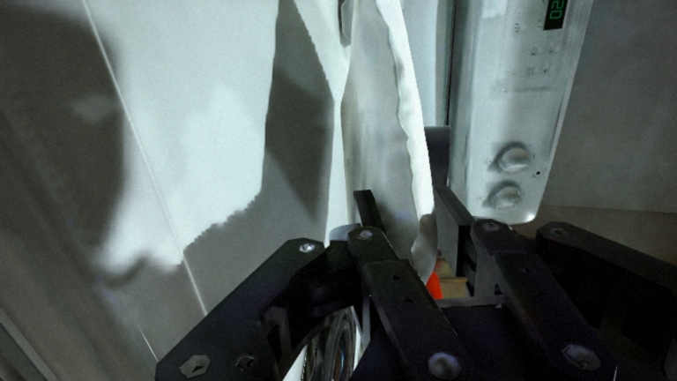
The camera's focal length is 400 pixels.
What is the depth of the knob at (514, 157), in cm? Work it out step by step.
Real size ≈ 4.7 cm
Endpoints: (499, 164), (527, 153)
Apparent size = √((527 − 499)² + (164 − 153)²) = 30 px
Distance = focal length × real size / apparent size = 400 × 4.7 / 30 = 62.7 cm
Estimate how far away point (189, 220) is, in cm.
13.4
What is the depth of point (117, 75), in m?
0.101
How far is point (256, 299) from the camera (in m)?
0.096
